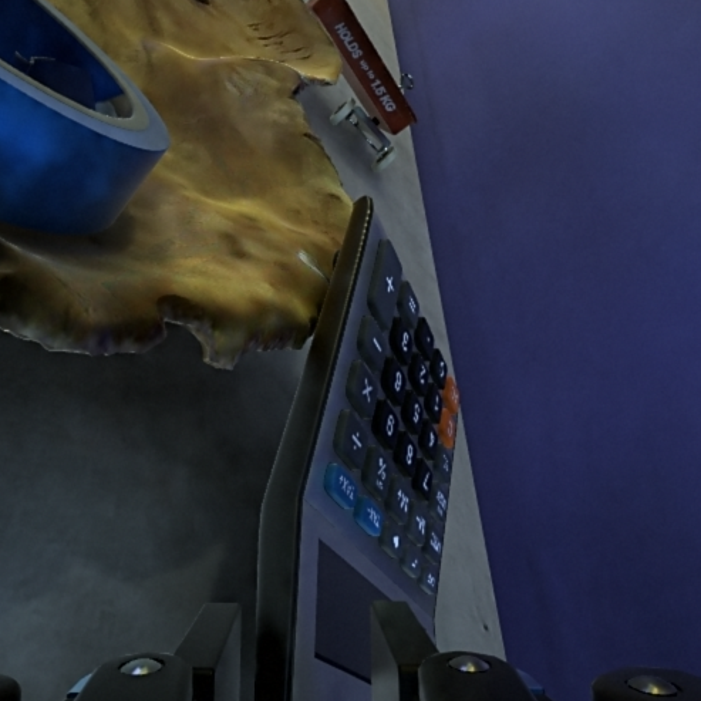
Is pixel 386,597 or is pixel 586,196 the farther one from the camera? Answer: pixel 586,196
Is the red toy wagon seen at 397,108 or is the calculator seen at 359,450 the farther one from the camera? Answer: the red toy wagon
Is pixel 347,492 or is pixel 84,169 the farther one from the camera? Answer: pixel 347,492
Is pixel 231,445 or is pixel 488,536 the farther one from the camera? Answer: pixel 488,536
Give the depth of pixel 396,664 relative to the camera. Answer: 7.8cm
Please compute the straight-line distance between the calculator seen at 359,450 and the red toy wagon seen at 397,108. Answer: 31.3cm
Taking depth into account, what's the distance between pixel 488,536 and pixel 586,196? Answer: 23.0cm
